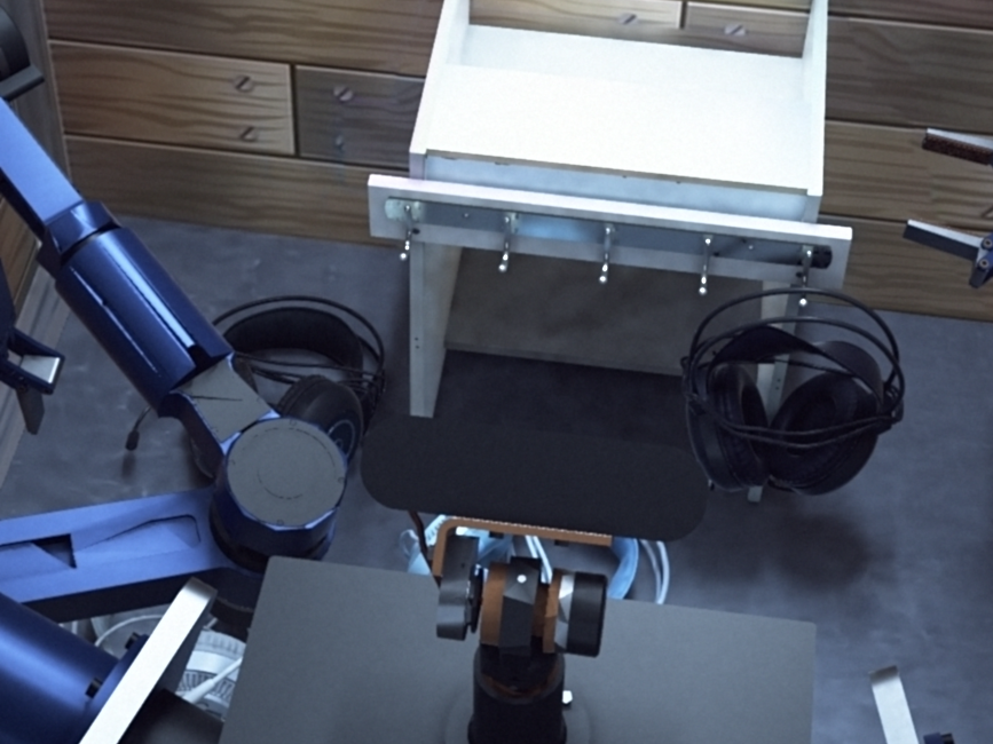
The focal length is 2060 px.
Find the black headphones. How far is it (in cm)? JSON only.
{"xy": [348, 414], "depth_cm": 186.0}
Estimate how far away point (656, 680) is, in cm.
103.7
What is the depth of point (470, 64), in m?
1.833
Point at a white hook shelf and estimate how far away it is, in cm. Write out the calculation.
Location: (613, 204)
Endpoints: (368, 194), (823, 149)
Span in pixels = sqrt((823 - 368)^2 + (194 - 149)^2) = 457 px
Actual span ≈ 36.6 cm
Depth = focal length * actual span / span in pixels = 2060 * 36.6 / 457 = 165.0 cm
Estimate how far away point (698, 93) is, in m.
1.689
